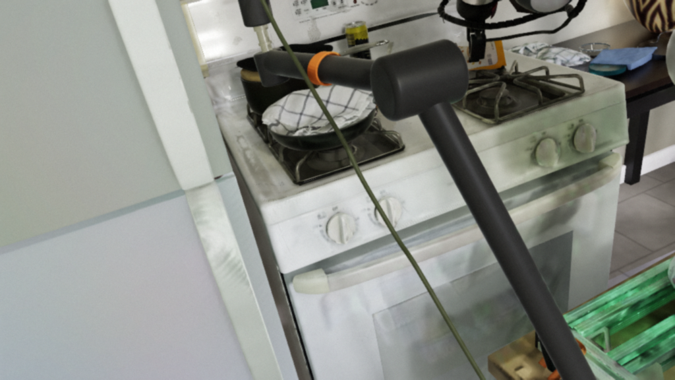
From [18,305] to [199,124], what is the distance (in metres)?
0.328

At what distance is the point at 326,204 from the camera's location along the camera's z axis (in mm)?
851

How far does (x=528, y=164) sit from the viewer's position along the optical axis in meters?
0.961

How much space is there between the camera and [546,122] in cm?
95.3

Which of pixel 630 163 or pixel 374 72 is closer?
pixel 374 72

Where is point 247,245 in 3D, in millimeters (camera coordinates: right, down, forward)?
(-130, 80, 728)

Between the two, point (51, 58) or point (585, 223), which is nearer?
point (51, 58)

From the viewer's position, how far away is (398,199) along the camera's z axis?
89.2 centimetres

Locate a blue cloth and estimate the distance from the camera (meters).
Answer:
(616, 57), 1.557 meters

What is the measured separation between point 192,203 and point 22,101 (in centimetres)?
22.1

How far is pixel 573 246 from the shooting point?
3.609 feet

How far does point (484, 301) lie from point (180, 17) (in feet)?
2.699

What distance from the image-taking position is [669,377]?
2.090ft

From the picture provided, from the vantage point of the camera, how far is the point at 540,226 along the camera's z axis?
103.5 cm

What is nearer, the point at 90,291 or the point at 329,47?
the point at 90,291

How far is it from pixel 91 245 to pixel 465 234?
1.965 feet

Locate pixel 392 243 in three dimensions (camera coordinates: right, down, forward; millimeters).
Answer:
(100, 97, 917)

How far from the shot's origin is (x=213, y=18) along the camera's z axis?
3.875ft

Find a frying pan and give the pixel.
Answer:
[306, 141]

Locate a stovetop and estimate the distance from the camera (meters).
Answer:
[342,169], 0.899 meters
